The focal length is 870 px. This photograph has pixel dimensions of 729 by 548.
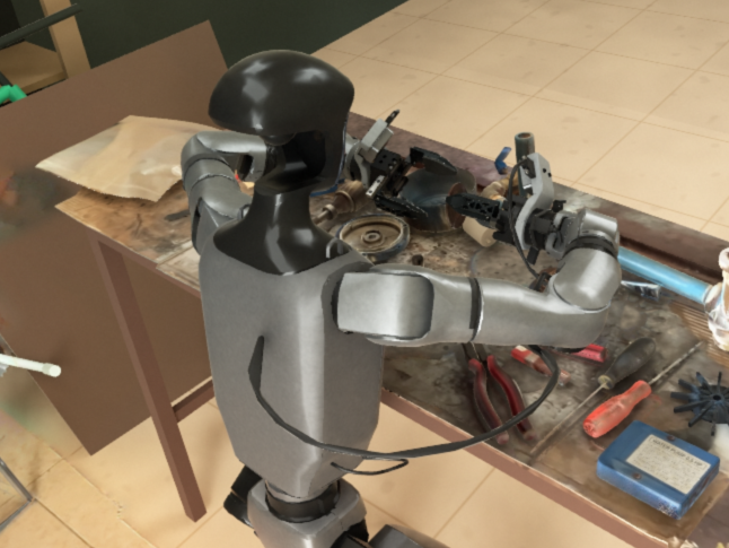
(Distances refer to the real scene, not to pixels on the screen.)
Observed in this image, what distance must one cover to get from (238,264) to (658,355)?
0.54 m

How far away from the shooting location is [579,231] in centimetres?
94.9

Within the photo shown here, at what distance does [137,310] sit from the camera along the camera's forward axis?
66.54 inches

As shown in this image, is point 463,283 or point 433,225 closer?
point 463,283

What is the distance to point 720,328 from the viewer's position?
0.92 m

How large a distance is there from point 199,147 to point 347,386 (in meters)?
0.42

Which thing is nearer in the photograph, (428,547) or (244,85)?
(244,85)

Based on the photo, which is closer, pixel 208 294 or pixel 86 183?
pixel 208 294

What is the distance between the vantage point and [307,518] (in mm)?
1058

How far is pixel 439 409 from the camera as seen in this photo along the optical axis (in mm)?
1040

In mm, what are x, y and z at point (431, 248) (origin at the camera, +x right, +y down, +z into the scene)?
(102, -40, 1323)

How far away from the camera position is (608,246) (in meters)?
0.95

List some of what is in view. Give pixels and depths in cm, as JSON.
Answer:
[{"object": "red handled pliers", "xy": [476, 353], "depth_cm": 109.9}, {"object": "red-orange screwdriver", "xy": [596, 420], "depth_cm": 96.2}, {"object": "beige rectangular sheet", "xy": [105, 166], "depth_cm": 156.7}, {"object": "blue terminal box lid", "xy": [665, 477], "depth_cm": 89.1}, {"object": "black fan impeller", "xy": [701, 398], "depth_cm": 99.6}]

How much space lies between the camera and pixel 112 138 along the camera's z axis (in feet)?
5.46

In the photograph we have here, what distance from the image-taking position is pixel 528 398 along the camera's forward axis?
103.9cm

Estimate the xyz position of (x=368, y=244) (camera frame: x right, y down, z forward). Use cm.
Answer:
(0.6, -4.5, 133.4)

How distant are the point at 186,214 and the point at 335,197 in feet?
0.86

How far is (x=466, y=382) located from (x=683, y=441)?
0.27 meters
